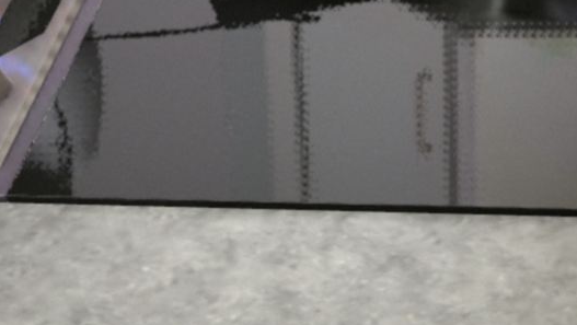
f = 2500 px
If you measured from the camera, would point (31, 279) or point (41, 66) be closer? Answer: Point (31, 279)
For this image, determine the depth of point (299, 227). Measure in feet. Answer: 5.5 feet
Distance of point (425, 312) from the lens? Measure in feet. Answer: 5.2 feet
